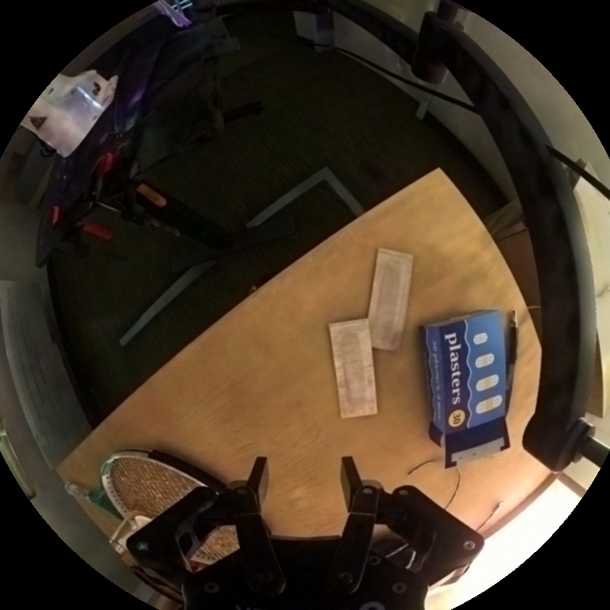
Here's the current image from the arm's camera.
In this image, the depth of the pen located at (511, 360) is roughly 0.182 meters.
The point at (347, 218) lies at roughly 0.967 meters from the camera.
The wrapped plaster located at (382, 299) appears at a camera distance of 0.204 meters.
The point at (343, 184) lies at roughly 0.969 meters from the camera.
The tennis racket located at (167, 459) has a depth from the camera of 0.214 meters.
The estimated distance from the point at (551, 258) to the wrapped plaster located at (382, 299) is 0.157 meters.
